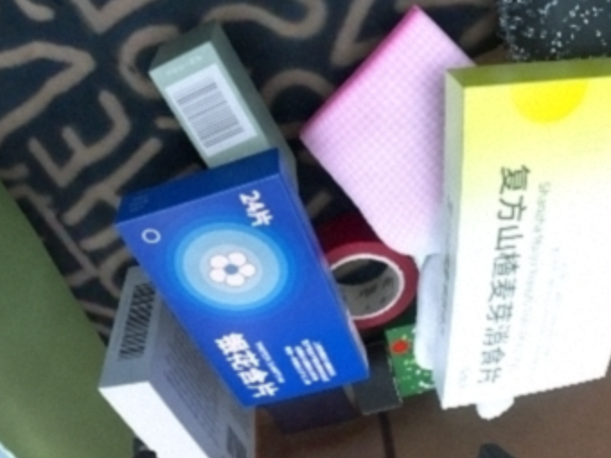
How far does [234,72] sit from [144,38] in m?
0.036

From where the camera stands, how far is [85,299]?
25.2cm

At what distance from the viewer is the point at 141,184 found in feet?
0.711

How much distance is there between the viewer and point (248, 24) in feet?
0.598

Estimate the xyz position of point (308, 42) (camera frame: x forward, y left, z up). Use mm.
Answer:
(188, -1, 61)

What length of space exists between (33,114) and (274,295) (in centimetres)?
10.7

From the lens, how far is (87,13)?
6.90 inches

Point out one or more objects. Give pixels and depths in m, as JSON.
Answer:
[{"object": "pink white glove", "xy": [399, 105], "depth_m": 0.174}, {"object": "yellow white medicine carton", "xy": [531, 299], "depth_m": 0.181}, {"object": "grey green pack", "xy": [212, 92], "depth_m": 0.170}, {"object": "blue medicine carton", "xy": [259, 248], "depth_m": 0.188}]

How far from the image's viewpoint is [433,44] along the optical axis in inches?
6.54

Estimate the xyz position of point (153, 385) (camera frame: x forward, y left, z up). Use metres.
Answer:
(0.191, 0.050, -0.053)

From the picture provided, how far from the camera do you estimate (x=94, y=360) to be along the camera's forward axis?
10.06 inches

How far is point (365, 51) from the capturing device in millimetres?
191

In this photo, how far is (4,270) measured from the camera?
20.1 cm
